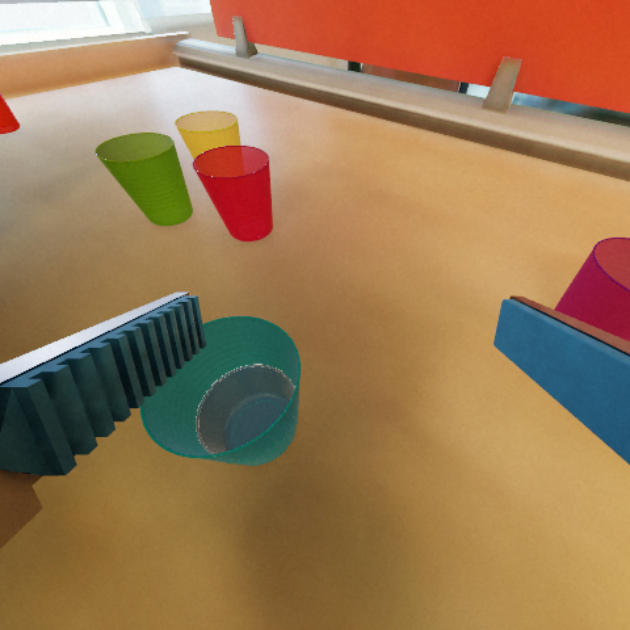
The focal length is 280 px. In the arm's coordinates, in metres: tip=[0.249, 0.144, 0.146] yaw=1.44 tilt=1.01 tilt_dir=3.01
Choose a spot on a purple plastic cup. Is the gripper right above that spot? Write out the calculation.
Purple plastic cup: at (616, 268)
Where the gripper would land: (345, 442)
Offset right in the picture ≈ 0.232 m
Offset up in the picture ≈ 0.126 m
Picture right, in the arm's axes = (cos(yaw), sin(yaw)) = (cos(1.44), sin(1.44)) = (0.130, 0.991)
Picture up, in the arm's axes = (-sin(yaw), cos(yaw)) = (-0.991, 0.130)
Move = offset right · picture right + offset up · picture up = 0.232 · (0.130, 0.991) + 0.126 · (-0.991, 0.130) = (-0.095, 0.246) m
Target = tip + move = (0.249, 0.144) + (-0.095, 0.246) = (0.154, 0.390) m
Length of the move = √((-0.095)² + 0.246²) = 0.264 m
Lined up (within 0.02 m)? 0.264 ≥ 0.02, so no
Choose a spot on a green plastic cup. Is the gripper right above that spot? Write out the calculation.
Green plastic cup: at (164, 192)
Where the gripper would land: (345, 442)
Offset right in the picture ≈ -0.205 m
Offset up in the picture ≈ 0.251 m
Picture right, in the arm's axes = (cos(yaw), sin(yaw)) = (cos(1.44), sin(1.44)) = (0.130, 0.991)
Picture up, in the arm's axes = (-sin(yaw), cos(yaw)) = (-0.991, 0.130)
Move = offset right · picture right + offset up · picture up = -0.205 · (0.130, 0.991) + 0.251 · (-0.991, 0.130) = (-0.275, -0.171) m
Target = tip + move = (0.249, 0.144) + (-0.275, -0.171) = (-0.026, -0.027) m
Length of the move = √((-0.275)² + (-0.171)²) = 0.324 m
Lined up (within 0.02 m)? 0.324 ≥ 0.02, so no
